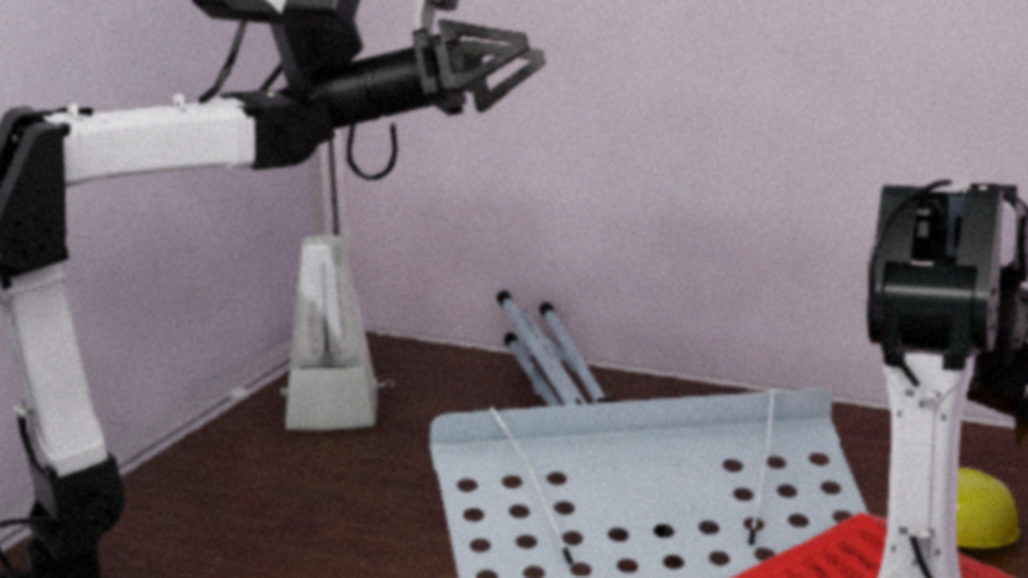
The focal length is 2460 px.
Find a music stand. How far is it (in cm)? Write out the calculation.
Pixel: (628, 476)
Edges: (435, 467), (837, 434)
Size in pixels = sqrt((837 - 435)^2 + (467 - 434)^2) = 403 px
Physical size: about 39.8 cm
Distance from the camera = focal length * physical size / size in pixels = 2460 * 39.8 / 403 = 242.9 cm
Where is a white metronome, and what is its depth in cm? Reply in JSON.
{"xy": [317, 395], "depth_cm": 265.7}
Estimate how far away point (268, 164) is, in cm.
219.6
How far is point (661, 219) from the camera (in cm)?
273.2
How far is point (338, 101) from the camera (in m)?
2.229
